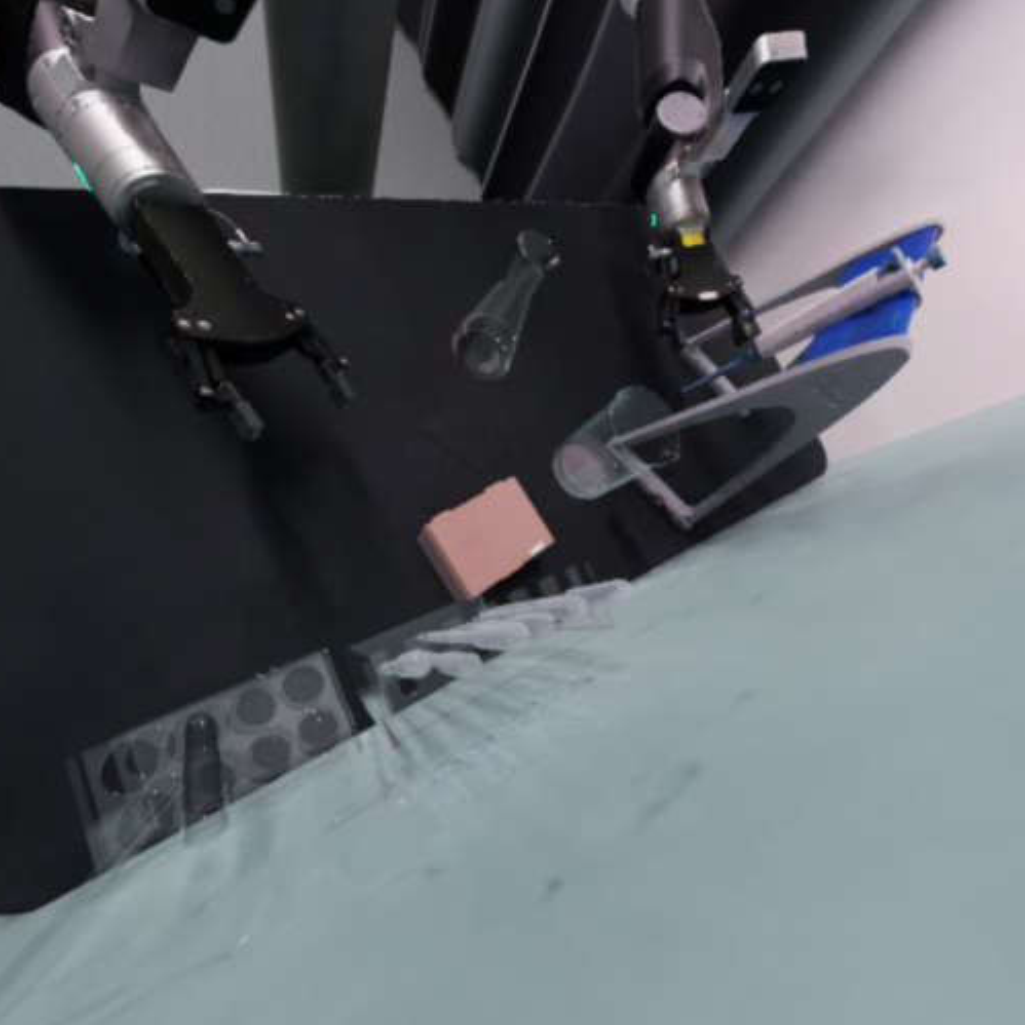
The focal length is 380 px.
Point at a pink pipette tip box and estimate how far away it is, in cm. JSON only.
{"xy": [498, 535], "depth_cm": 38.7}
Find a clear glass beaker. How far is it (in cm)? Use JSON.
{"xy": [621, 452], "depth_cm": 39.5}
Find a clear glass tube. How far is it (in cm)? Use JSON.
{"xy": [202, 734], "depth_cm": 24.4}
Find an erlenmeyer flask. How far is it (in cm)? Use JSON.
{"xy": [502, 319], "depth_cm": 42.1}
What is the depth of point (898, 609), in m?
0.171
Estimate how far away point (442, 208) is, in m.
0.542
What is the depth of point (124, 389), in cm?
35.2
